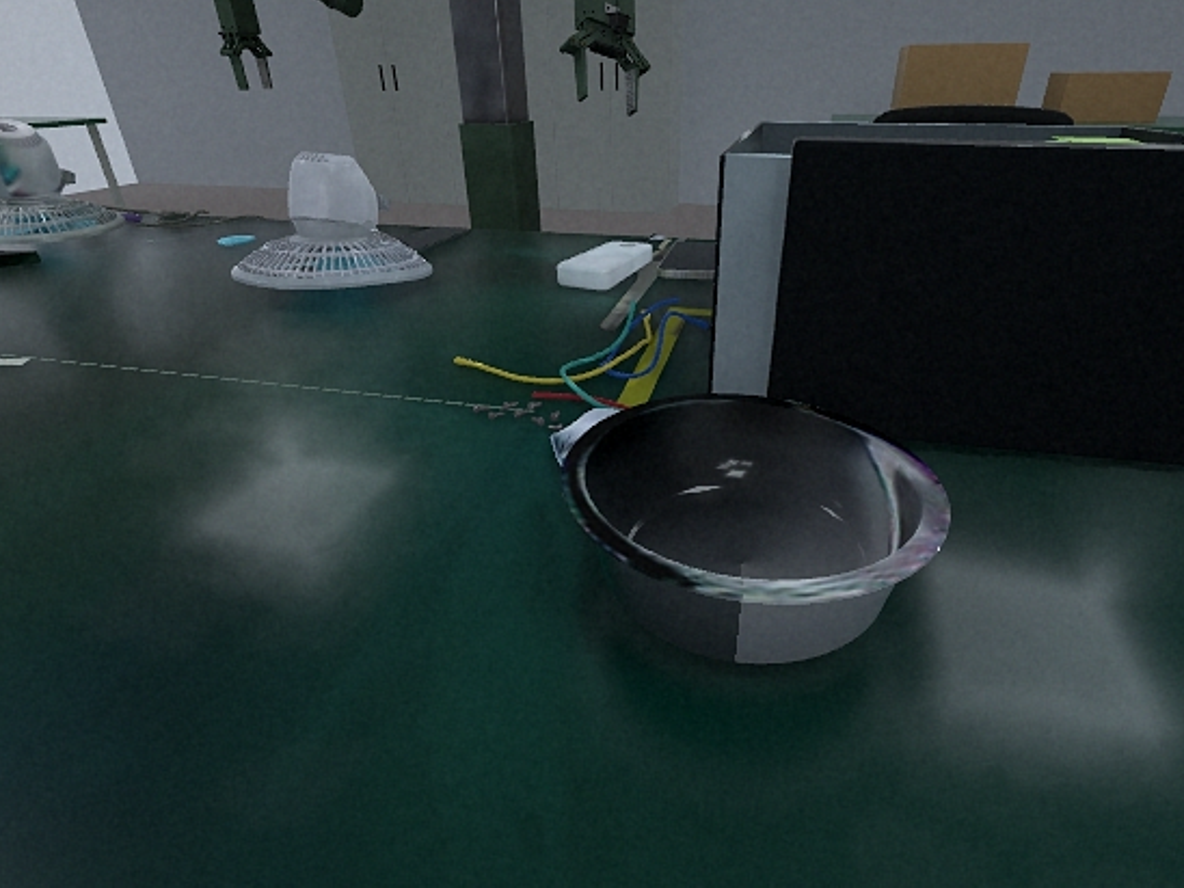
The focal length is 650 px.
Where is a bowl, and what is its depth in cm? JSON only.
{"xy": [714, 519], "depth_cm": 37.5}
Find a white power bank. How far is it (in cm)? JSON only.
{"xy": [577, 268], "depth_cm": 77.6}
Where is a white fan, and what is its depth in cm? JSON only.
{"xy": [342, 212], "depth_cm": 74.9}
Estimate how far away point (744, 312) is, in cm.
47.3
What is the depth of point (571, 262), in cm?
79.3
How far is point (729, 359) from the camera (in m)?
0.493
